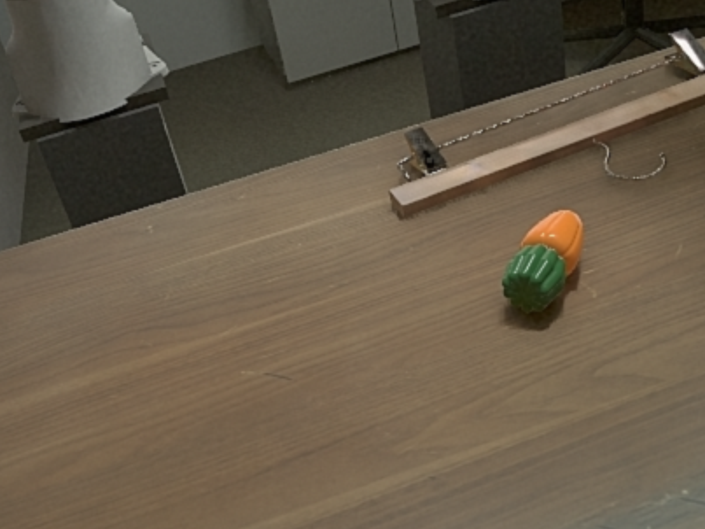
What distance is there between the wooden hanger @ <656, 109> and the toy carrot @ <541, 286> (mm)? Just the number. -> 270
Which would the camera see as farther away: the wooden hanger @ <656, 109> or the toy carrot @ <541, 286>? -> wooden hanger
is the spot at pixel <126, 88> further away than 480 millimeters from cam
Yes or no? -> Yes
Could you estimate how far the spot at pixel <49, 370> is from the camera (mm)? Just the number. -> 651
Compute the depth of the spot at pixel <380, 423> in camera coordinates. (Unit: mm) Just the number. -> 554
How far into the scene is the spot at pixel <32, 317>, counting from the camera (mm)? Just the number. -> 709
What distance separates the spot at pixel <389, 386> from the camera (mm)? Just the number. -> 578
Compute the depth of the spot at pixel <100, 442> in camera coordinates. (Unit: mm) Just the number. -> 583
